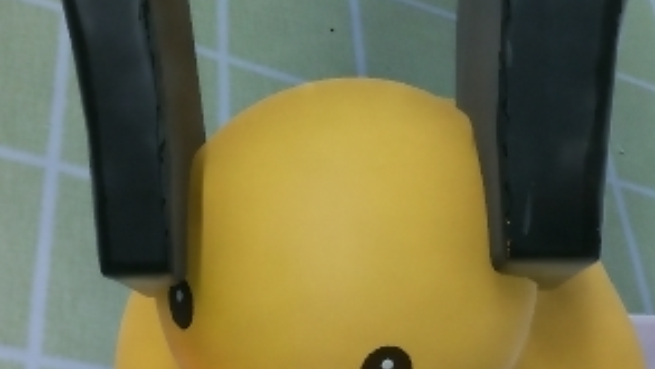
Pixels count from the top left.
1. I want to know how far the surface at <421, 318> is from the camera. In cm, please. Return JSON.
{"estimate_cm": 9}
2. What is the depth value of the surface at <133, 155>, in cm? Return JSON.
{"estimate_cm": 8}
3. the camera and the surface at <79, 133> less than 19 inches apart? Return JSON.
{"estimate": true}
